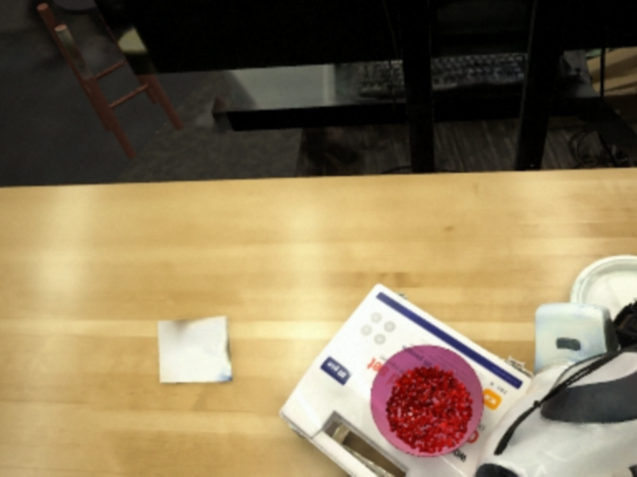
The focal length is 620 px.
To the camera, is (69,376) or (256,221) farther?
(256,221)

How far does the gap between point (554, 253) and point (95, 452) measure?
670 mm

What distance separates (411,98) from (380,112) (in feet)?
0.443

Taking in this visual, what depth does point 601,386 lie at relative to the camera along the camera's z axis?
0.426 metres

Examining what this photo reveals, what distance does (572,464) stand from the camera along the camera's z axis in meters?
0.425

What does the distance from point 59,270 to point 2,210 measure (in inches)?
7.71

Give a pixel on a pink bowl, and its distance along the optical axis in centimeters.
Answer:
(468,374), 66.9 centimeters

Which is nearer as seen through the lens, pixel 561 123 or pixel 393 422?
pixel 393 422

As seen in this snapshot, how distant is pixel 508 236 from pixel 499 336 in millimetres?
159

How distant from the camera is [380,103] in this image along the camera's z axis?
1460 mm

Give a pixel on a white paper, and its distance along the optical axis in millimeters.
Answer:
[210, 353], 860 millimeters

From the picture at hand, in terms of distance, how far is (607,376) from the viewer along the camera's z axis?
43.6 cm

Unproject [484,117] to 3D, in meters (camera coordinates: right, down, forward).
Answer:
(0.396, -0.289, 1.454)

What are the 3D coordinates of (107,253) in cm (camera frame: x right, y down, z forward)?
(-33.5, 2.4, 99.9)

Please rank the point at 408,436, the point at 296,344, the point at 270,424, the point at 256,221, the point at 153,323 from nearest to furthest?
1. the point at 408,436
2. the point at 270,424
3. the point at 296,344
4. the point at 153,323
5. the point at 256,221

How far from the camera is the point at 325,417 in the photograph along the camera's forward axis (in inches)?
28.32

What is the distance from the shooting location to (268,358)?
843 mm

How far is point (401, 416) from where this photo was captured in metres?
0.682

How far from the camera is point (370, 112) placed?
148.3cm
